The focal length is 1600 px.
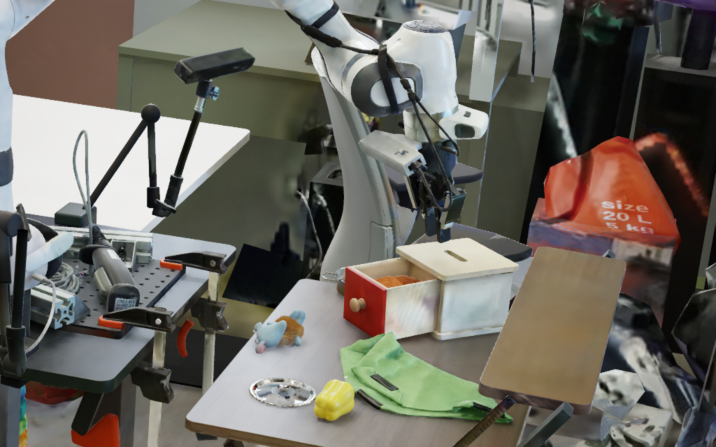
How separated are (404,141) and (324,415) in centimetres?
48.0

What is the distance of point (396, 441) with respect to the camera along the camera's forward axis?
2202mm

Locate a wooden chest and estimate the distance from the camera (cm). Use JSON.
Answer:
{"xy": [470, 272], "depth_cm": 255.9}

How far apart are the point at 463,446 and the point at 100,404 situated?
0.618m

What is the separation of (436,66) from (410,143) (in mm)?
129

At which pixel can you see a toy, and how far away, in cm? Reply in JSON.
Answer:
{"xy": [268, 337], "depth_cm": 246.1}

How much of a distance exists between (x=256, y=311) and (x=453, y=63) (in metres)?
2.139

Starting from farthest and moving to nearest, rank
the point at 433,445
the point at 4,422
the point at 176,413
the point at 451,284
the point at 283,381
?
the point at 176,413
the point at 4,422
the point at 451,284
the point at 283,381
the point at 433,445

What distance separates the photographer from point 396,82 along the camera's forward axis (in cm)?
240.6

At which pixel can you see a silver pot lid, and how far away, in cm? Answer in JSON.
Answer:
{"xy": [280, 386], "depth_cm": 230.8}

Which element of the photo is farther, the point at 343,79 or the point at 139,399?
the point at 139,399

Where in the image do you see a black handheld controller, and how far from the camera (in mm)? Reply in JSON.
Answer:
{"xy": [107, 276], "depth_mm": 2342}

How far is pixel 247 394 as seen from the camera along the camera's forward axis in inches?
90.56

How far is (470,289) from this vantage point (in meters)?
2.577

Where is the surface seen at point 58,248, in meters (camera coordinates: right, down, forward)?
(-0.413, 0.035, 2.210)

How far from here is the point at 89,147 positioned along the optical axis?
3342 mm

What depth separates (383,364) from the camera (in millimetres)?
2406

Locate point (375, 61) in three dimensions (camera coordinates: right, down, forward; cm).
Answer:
(2.7, -24.4, 240.9)

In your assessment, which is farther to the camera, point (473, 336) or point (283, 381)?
point (473, 336)

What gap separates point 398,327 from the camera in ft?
8.318

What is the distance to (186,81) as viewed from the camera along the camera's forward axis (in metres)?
2.618

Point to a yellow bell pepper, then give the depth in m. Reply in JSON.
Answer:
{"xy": [343, 403], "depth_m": 2.240}

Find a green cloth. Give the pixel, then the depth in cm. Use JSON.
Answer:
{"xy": [387, 385], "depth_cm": 235.0}
